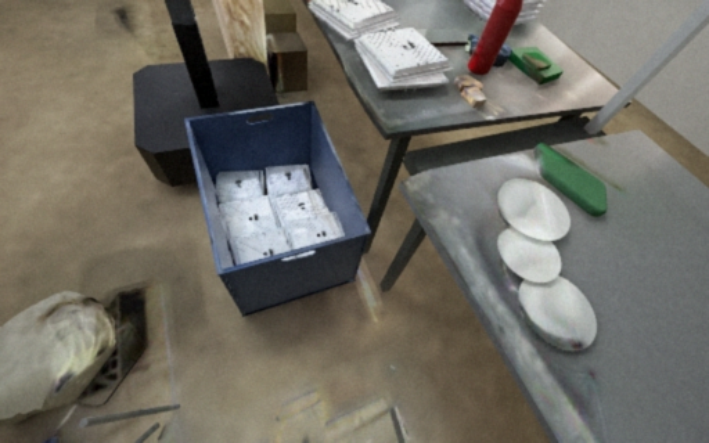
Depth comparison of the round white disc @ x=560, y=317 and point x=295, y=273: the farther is point x=295, y=273.
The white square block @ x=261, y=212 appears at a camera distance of 1194 mm.
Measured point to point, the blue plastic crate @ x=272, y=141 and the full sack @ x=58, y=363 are 1000 mm apart.
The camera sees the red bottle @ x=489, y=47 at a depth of 822 mm.
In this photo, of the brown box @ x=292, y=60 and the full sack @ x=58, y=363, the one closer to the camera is the full sack.
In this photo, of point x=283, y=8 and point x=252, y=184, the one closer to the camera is point x=252, y=184.
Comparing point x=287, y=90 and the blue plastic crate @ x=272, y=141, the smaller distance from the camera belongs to the blue plastic crate @ x=272, y=141.
